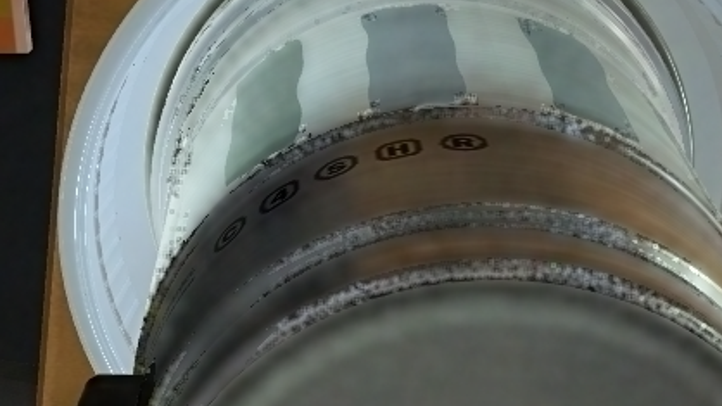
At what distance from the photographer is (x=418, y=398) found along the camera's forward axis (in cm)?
11.9

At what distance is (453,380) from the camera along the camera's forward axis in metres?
0.118

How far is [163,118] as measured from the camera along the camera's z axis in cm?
22.6

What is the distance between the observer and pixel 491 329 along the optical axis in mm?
117

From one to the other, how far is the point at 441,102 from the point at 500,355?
38mm

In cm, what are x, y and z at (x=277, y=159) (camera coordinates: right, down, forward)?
(-0.9, -0.5, 14.7)

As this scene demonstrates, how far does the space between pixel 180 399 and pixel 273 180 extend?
1.20 inches

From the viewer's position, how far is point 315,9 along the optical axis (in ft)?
0.647

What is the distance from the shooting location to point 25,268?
3.091ft

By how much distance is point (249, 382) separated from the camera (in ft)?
0.387

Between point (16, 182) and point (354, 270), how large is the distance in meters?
0.834

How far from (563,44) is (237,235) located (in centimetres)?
6.2

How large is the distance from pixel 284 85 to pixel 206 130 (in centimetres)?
2.1

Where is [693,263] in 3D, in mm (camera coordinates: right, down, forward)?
(31, 6, 127)

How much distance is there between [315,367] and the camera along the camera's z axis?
11.8cm

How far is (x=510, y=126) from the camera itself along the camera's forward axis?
0.143 m

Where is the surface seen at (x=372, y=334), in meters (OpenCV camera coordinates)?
(0.001, 0.011, 0.117)

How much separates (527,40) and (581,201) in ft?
0.170
